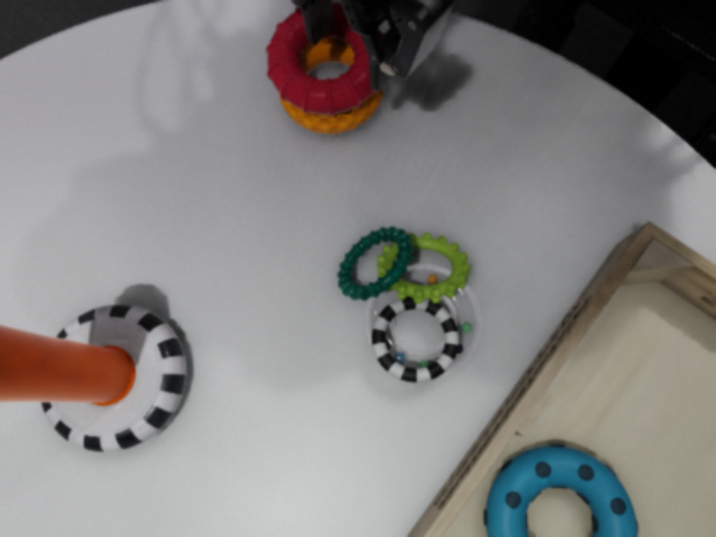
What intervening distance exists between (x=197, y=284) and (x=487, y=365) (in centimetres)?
23.0

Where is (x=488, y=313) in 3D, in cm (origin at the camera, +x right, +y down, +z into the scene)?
(9.8, 3.4, 41.9)

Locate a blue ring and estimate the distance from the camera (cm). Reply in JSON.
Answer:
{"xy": [504, 515], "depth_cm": 35.8}

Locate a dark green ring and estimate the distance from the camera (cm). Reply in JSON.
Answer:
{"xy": [344, 269], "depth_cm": 41.8}

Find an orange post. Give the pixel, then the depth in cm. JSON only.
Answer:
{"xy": [87, 388], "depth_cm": 34.3}

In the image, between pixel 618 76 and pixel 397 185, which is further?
pixel 618 76

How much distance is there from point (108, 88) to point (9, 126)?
0.296 feet

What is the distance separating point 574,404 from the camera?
39.8cm

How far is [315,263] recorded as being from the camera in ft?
1.430

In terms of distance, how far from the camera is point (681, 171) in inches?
17.24

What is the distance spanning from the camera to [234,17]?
1.617ft

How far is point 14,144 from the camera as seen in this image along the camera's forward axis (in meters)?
0.475

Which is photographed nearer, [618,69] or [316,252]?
[316,252]

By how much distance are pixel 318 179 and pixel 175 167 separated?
0.120 metres

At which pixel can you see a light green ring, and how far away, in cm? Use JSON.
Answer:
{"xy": [456, 260], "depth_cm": 40.6}

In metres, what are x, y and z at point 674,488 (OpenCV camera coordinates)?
(0.217, 0.151, 0.382)

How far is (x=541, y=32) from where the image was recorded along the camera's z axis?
0.546m

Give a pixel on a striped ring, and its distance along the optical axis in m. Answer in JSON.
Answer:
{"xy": [445, 355], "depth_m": 0.382}

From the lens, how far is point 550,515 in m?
0.382

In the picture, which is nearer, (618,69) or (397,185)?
(397,185)

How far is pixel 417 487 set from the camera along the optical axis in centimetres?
39.3

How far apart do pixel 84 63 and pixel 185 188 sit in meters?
0.154
